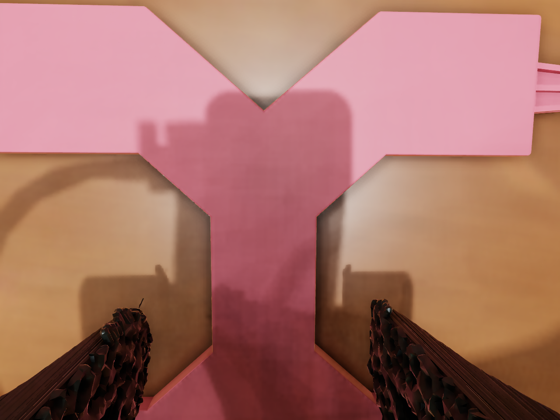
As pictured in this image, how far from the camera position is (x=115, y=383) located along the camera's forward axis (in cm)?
8.0

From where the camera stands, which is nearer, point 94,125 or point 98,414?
point 98,414

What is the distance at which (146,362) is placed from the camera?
0.098 m

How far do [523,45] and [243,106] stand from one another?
8.5cm

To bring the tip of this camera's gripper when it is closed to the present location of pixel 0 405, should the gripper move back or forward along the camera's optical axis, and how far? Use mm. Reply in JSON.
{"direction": "back", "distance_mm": 44}

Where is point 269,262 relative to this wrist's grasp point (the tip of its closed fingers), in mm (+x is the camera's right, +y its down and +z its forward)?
(2, -14, 17)

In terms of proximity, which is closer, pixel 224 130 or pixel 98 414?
pixel 98 414

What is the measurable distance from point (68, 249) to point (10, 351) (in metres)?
0.040

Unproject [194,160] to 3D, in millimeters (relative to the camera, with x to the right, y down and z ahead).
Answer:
(-25, -14, 113)

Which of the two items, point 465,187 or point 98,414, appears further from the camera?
point 465,187

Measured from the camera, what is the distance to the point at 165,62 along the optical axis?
0.110m

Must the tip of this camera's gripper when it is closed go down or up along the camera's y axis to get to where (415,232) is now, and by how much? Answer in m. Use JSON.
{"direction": "up", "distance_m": 0.022}

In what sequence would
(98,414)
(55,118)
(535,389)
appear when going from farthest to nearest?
(535,389) > (55,118) > (98,414)

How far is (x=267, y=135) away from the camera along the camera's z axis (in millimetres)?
113

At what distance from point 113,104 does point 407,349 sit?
0.099 meters

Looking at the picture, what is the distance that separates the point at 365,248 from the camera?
12.7cm

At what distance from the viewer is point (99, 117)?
111mm

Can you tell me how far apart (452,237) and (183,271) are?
0.089m

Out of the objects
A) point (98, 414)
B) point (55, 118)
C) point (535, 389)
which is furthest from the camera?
point (535, 389)

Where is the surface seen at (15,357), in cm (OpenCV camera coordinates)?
(-8.7, 4.8, 12.6)

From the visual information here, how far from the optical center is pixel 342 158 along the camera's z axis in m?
0.115

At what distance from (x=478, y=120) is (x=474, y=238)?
0.039 metres

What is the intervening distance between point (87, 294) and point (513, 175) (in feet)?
0.474

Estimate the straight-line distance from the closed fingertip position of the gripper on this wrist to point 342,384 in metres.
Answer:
0.043

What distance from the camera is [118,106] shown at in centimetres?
11.0

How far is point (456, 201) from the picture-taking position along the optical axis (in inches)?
4.97

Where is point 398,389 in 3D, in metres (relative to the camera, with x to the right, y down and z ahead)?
(0.025, 0.038, 0.080)
